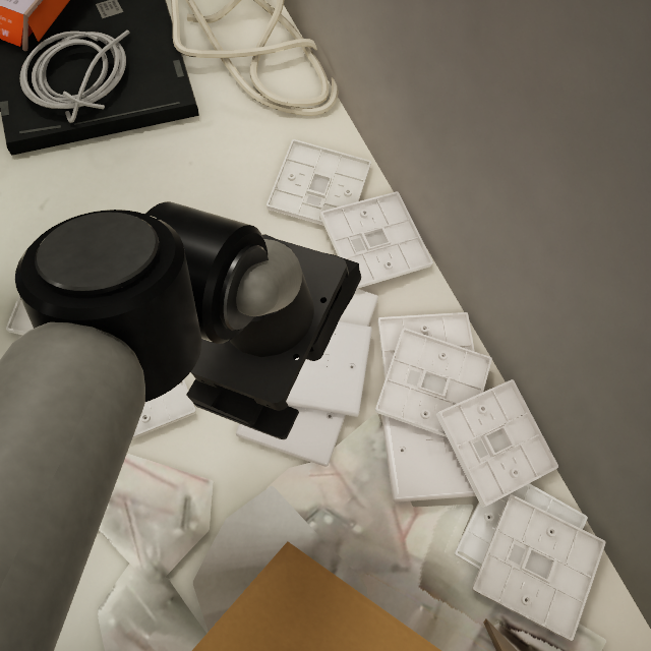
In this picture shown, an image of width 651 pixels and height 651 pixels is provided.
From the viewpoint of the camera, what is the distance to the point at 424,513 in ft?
2.16

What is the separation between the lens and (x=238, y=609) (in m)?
0.51

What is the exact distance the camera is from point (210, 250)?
326mm

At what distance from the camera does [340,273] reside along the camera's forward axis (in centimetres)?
45.8

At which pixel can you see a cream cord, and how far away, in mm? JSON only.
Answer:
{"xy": [309, 42], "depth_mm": 839}

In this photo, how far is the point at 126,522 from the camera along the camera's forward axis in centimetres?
63.6

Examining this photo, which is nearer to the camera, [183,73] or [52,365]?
[52,365]

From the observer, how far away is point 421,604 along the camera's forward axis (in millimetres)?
622

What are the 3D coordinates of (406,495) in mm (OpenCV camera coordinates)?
(70, 148, 645)

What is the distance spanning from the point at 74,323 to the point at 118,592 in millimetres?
423

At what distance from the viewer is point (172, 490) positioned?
25.61 inches

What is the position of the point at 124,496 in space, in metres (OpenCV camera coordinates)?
(-0.174, 0.149, 0.646)

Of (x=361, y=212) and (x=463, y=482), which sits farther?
(x=361, y=212)

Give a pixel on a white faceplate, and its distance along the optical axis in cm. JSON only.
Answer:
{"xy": [313, 171], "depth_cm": 78.7}

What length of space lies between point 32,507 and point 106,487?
0.03 metres

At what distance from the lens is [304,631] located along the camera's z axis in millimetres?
485

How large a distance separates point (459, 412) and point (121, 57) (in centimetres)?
52.4

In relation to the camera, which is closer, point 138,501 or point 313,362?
point 138,501

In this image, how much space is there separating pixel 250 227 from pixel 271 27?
573 mm
